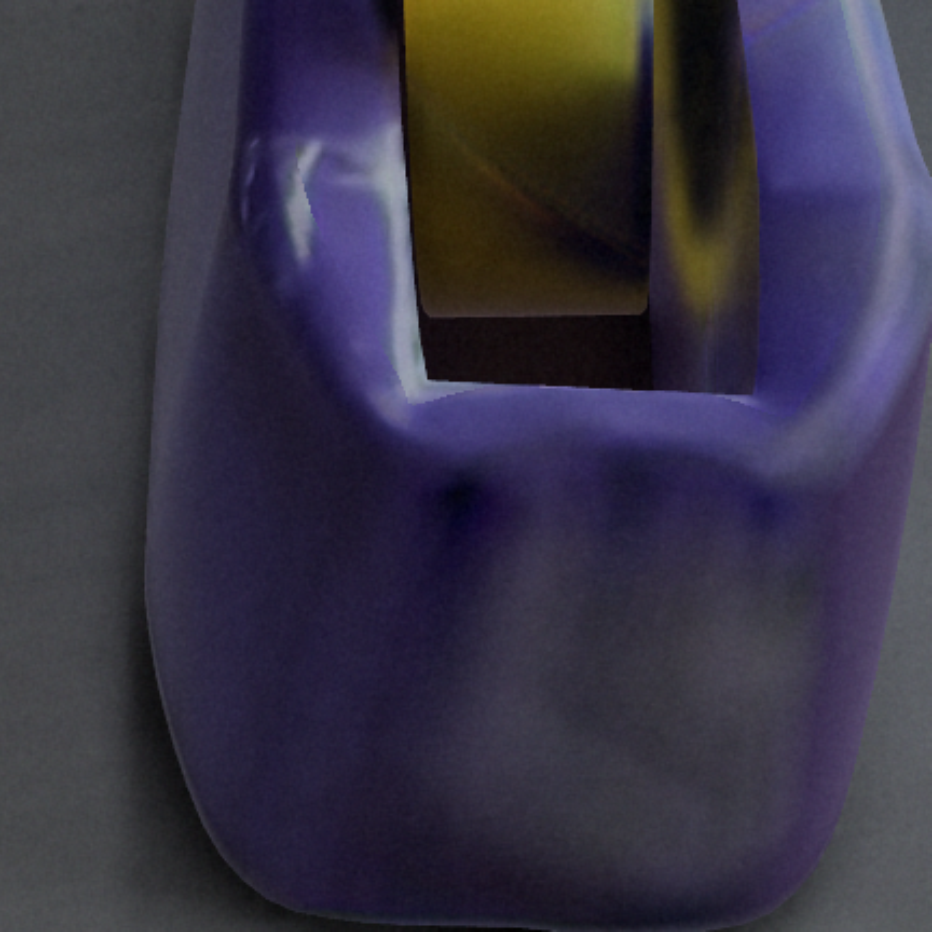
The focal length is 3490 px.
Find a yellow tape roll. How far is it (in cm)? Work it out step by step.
Position in the image: (549, 74)
Edges: (409, 158), (650, 158)
Apparent size = 650 - 409 = 241 px
True size ≈ 2.3 cm
Distance = focal length * true size / apparent size = 3490 * 2.3 / 241 = 33.3 cm
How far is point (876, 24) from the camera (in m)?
0.343
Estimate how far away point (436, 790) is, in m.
0.367
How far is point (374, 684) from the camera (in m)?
0.349
